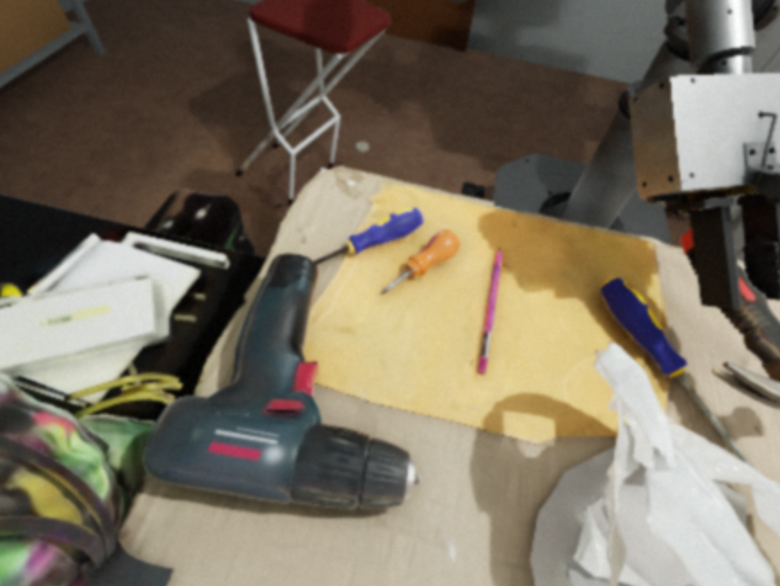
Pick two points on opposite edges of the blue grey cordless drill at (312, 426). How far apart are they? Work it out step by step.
Actual span ≈ 15.7 cm
Edge pixels: (233, 369), (409, 496)
Apparent span = √((409 - 233)² + (496 - 369)²) = 217 px
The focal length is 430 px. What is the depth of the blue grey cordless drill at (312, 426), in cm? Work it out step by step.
Depth = focal length × actual span / apparent span = 430 × 15.7 / 217 = 31.1 cm
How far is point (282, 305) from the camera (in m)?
0.349
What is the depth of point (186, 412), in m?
0.291
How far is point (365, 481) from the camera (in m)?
0.281
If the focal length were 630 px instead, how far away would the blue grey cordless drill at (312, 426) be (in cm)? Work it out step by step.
Depth = focal length × actual span / apparent span = 630 × 15.7 / 217 = 45.6 cm
